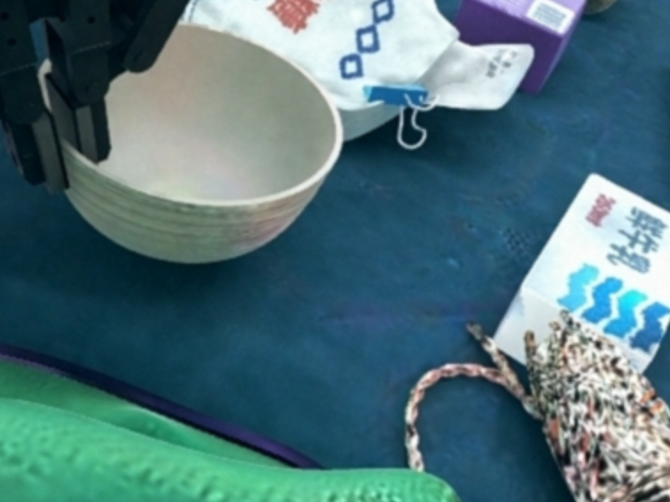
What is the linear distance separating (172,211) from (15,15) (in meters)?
0.083

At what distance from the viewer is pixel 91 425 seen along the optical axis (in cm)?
23.3

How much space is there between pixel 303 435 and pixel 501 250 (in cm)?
16.0

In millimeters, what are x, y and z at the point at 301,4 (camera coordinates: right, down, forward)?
(-18, -135, 485)

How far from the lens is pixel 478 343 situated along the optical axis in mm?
389

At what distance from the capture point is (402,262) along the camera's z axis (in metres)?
0.417

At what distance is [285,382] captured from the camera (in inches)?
13.79

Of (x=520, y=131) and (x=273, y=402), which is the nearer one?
(x=273, y=402)

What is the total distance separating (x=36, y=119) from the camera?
0.293 m

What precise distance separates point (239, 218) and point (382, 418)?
0.099 m

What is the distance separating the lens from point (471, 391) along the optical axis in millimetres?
368

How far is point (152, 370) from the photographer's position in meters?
0.340

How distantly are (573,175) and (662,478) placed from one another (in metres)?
0.246

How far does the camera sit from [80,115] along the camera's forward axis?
30.4 cm

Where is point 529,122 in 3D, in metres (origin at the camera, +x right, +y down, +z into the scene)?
(0.119, -0.079, 0.534)

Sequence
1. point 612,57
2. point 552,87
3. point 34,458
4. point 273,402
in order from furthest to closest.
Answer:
point 612,57 > point 552,87 > point 273,402 > point 34,458

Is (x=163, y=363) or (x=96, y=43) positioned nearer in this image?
(x=96, y=43)
